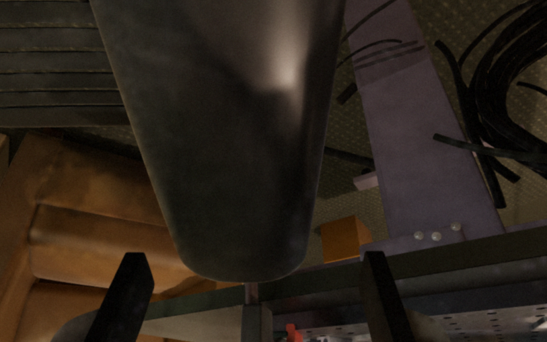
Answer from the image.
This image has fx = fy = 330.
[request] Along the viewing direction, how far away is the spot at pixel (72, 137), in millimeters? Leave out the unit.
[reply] 1173
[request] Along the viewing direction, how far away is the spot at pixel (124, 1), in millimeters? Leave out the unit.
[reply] 63
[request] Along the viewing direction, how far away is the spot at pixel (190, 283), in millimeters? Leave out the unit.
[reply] 1214
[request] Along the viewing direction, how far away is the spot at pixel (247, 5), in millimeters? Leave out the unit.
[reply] 62
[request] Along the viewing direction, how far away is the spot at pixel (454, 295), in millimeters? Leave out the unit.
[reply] 205
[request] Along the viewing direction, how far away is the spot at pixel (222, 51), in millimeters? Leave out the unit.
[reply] 68
